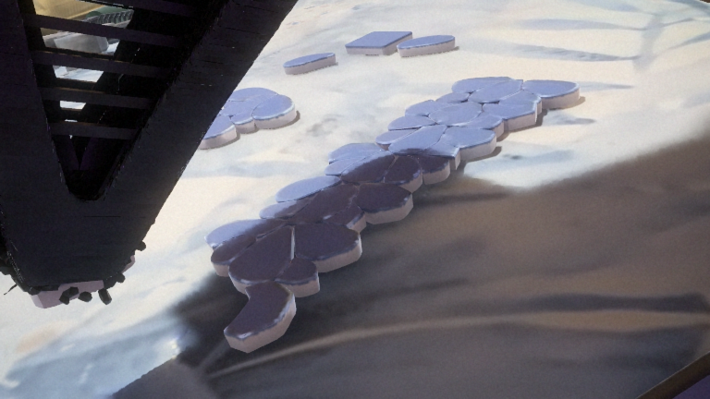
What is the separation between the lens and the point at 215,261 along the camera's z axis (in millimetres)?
160

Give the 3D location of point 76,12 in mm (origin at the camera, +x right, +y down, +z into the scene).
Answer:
(-196, -132, 542)

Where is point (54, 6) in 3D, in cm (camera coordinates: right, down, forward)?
(-20.8, -13.3, 53.1)

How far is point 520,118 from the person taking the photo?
0.197 m

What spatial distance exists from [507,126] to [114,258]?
0.114 m

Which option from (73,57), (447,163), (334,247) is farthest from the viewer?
(447,163)

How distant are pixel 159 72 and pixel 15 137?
0.072 feet

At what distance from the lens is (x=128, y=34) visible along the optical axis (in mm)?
109

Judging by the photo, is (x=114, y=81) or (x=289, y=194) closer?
(x=114, y=81)

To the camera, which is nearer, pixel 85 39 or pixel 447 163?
pixel 447 163

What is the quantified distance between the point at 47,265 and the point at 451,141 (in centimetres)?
10.7

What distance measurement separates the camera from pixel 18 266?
0.111 meters

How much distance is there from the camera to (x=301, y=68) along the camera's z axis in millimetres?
297

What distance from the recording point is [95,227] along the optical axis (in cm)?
11.5

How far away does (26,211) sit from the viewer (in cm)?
10.8

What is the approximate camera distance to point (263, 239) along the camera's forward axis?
0.540ft
